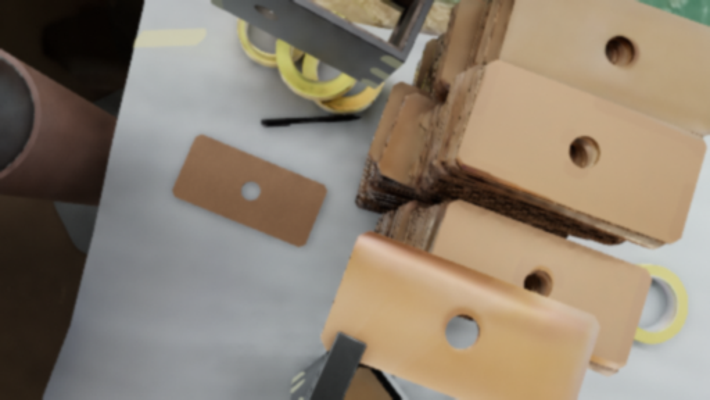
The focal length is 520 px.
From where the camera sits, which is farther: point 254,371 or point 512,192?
point 254,371

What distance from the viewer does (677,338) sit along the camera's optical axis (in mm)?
759

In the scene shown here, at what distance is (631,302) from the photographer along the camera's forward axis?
0.46 meters

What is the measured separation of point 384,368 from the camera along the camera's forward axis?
1.243 ft

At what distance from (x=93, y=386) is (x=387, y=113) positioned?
1.708ft

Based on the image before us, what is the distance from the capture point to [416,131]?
0.54 meters

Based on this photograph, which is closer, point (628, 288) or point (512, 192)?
point (512, 192)

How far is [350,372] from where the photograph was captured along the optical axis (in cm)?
37.0

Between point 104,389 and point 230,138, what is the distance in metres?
0.37

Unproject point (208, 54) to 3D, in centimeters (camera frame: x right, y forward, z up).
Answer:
(-20.2, 72.2, 20.0)

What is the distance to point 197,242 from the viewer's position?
706mm

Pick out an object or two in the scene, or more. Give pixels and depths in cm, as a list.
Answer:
- brown panel [201,175]: 70.6 cm
- yellow tape roll [323,86]: 68.4 cm

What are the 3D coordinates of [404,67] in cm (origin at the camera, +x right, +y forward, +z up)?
(7.0, 74.6, 18.9)

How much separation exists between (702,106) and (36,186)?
0.77 metres

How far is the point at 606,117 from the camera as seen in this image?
0.42 metres

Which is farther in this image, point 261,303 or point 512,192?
point 261,303

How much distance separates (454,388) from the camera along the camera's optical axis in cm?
38.1

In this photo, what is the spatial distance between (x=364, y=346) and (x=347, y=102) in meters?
0.41
